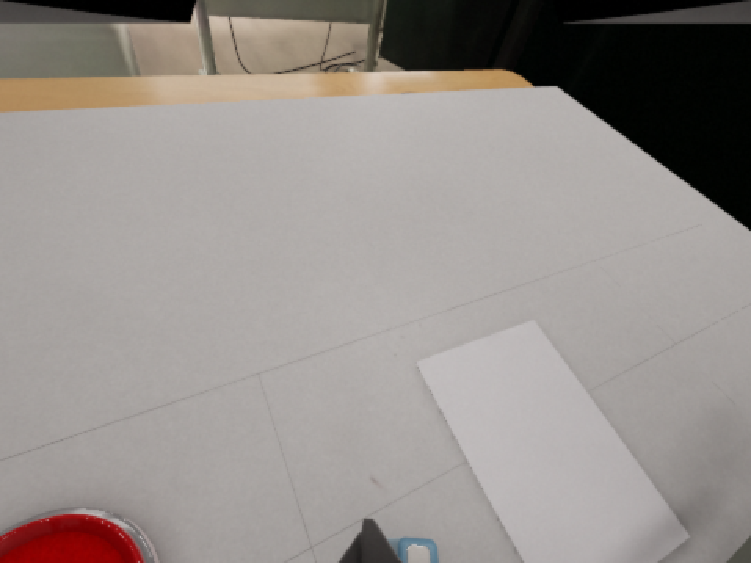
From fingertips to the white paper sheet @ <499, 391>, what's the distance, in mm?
153 mm

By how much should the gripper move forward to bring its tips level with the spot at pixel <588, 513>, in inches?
3.7 in

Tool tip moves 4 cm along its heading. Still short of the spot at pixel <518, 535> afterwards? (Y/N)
Y

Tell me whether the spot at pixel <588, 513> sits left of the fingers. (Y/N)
N

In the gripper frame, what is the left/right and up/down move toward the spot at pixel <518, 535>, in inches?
3.0 in to the right, 2.2 in down

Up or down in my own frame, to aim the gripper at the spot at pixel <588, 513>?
down

